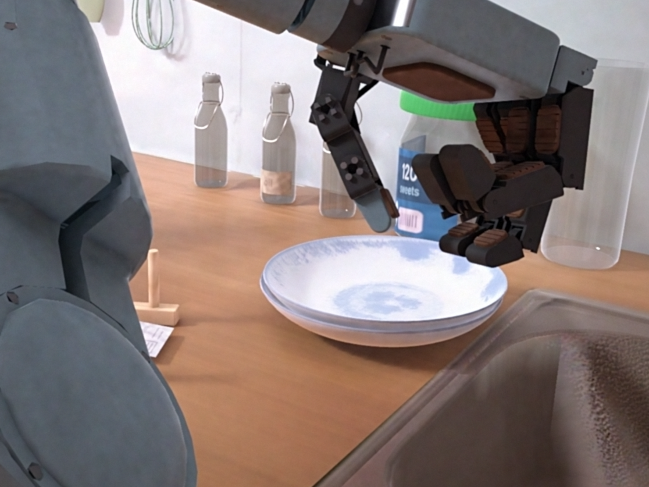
**Question:** How wide is the swing top bottle at (276, 185) where the fingers would close on it?
**Answer:** 44 mm.

**Question:** The swing top bottle at (276, 185) — real length?
**Answer:** 154 mm.

**Question:** Compute the depth of the swing top bottle at (276, 185) in camera coordinates.
**Answer:** 1013 mm.

**Question:** Length of the straight line joining the blue patterned dish at (435, 333) and the swing top bottle at (276, 185)?
**Answer:** 465 mm.

